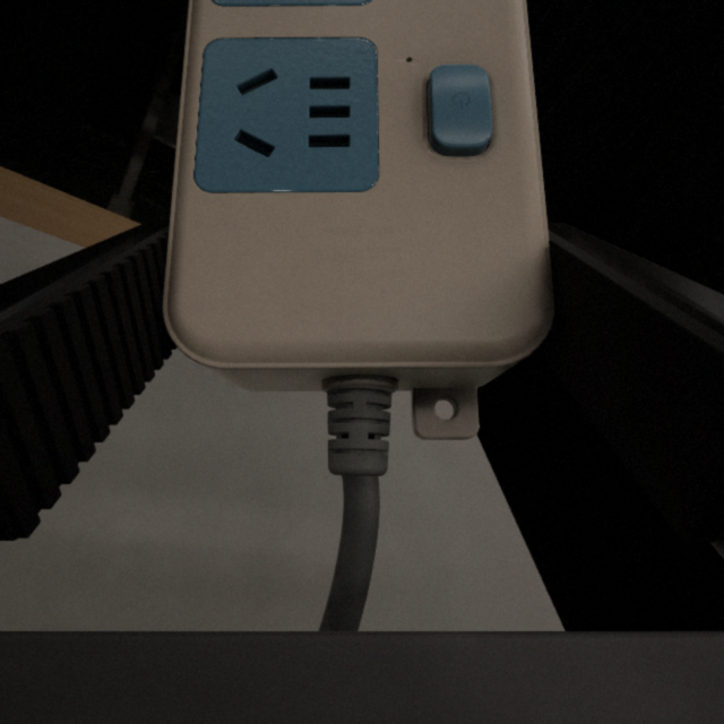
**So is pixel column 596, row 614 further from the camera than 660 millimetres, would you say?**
yes

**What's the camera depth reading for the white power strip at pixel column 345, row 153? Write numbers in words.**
ninety millimetres

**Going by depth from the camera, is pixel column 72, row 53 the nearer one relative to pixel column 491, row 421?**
yes

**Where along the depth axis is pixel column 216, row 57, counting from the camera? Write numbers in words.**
ninety-four millimetres

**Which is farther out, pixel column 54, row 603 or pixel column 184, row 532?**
pixel column 184, row 532

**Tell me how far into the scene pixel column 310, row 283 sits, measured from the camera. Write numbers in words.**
eighty-four millimetres

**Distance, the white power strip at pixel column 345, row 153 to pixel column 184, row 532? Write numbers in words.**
two hundred twenty millimetres

